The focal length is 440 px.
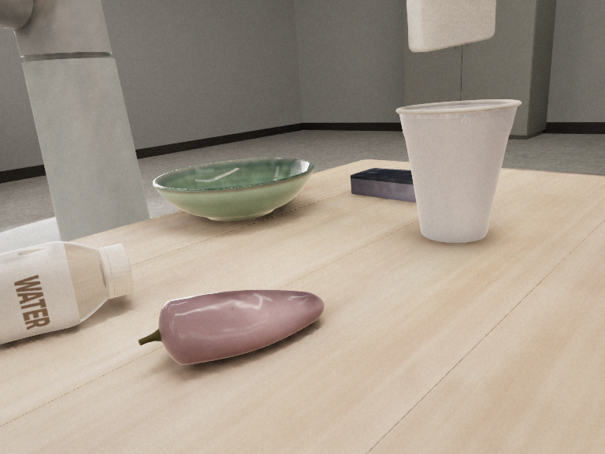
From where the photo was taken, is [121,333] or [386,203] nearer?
[121,333]

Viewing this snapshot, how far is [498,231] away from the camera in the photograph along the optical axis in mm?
433

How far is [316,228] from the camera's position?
0.489 metres

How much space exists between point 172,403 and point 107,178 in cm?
69.3

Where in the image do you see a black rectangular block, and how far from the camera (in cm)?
(374, 187), 59.1 cm

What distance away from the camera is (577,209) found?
47.8 cm

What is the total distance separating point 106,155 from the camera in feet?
2.687

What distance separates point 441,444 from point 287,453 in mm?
66

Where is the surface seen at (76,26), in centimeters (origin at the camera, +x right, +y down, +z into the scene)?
(-38.2, -34.0, 75.0)

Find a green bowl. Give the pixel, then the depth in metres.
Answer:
(203, 198), 0.480 metres

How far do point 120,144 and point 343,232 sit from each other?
0.562 m

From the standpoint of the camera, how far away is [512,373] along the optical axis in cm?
23.0

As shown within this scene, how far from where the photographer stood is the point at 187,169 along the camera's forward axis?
2.054ft

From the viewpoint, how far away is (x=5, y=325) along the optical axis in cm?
28.9

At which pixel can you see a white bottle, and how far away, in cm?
(81, 287), 30.3 cm

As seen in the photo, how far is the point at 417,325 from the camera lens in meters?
0.282

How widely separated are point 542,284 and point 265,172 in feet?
1.372

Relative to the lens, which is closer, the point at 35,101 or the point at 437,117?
the point at 437,117

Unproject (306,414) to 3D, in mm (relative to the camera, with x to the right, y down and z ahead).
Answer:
(2, 90, 213)

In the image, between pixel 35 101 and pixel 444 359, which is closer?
pixel 444 359

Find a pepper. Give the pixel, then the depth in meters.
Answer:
(215, 338), 0.247 meters

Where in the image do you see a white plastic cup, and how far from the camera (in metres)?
(443,171), 0.385 metres
